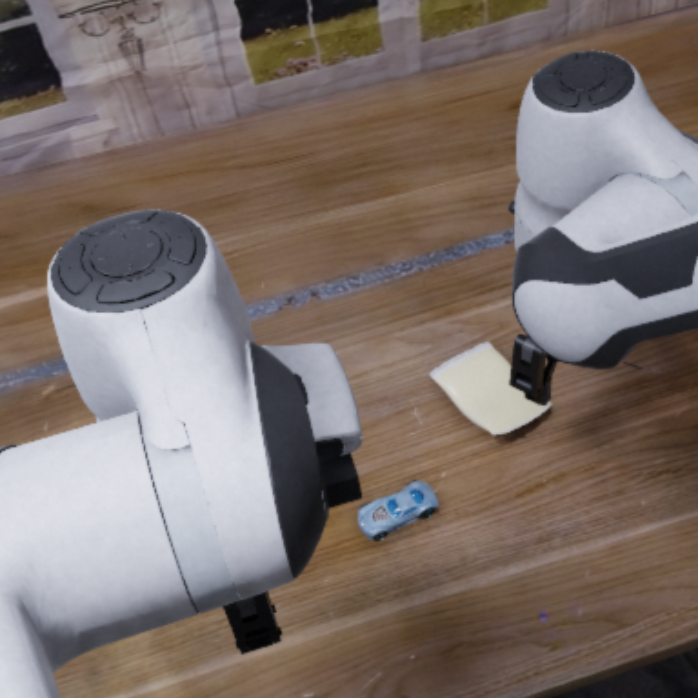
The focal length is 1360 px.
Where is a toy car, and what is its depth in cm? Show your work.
Pixel: (397, 506)
Edge pixels: (360, 528), (434, 492)
Span in pixels = √((434 − 360)² + (528 − 492)²) = 82 px
Physical span ≈ 7.5 cm
Depth = focal length × physical span ÷ span in pixels = 1360 × 7.5 ÷ 82 = 124.4 cm
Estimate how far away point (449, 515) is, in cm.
124.0
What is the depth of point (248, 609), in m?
0.763
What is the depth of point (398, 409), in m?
1.306
